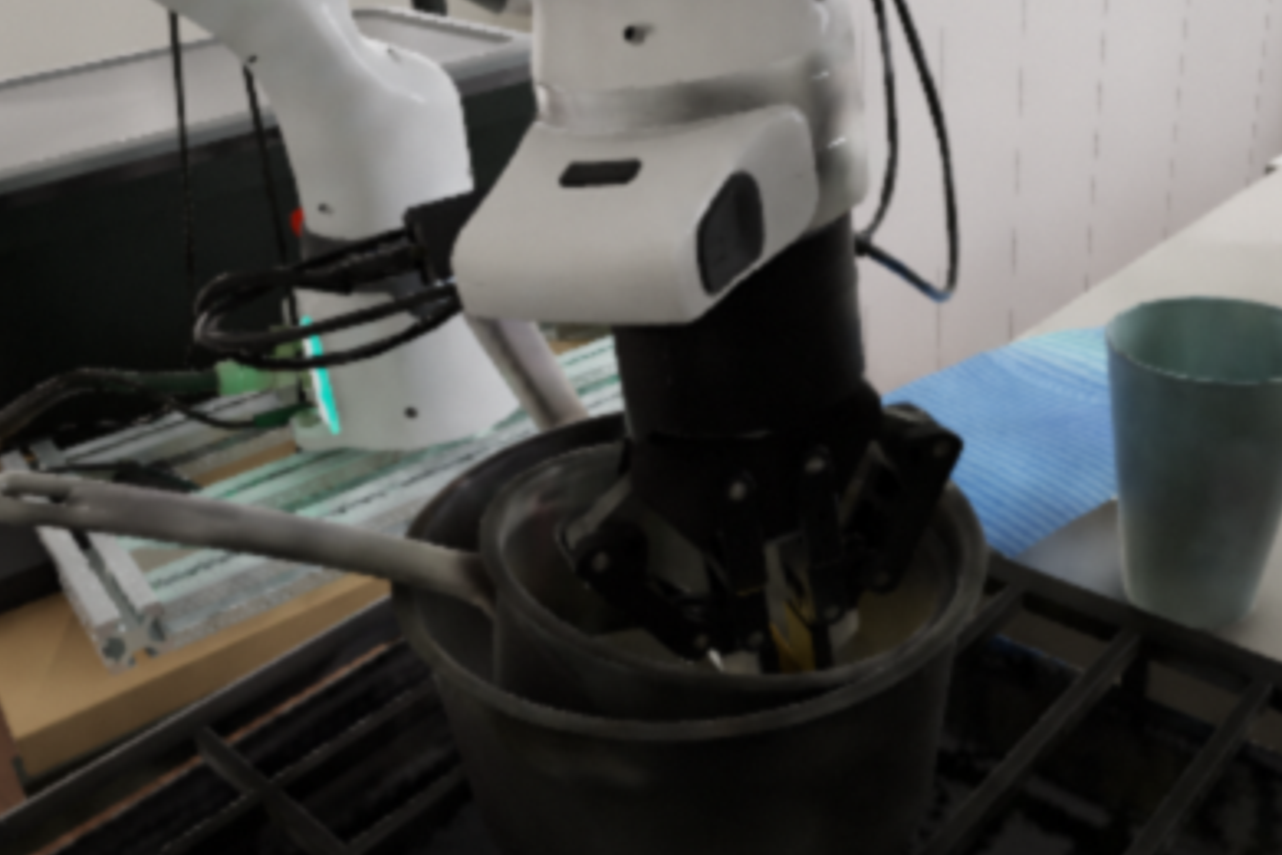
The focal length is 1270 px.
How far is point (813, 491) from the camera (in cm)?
39.0
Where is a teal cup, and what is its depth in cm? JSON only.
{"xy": [1201, 521], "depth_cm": 53.3}
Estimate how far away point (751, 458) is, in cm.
38.7
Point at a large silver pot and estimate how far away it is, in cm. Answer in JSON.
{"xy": [744, 797], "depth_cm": 35.6}
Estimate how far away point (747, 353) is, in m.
0.346
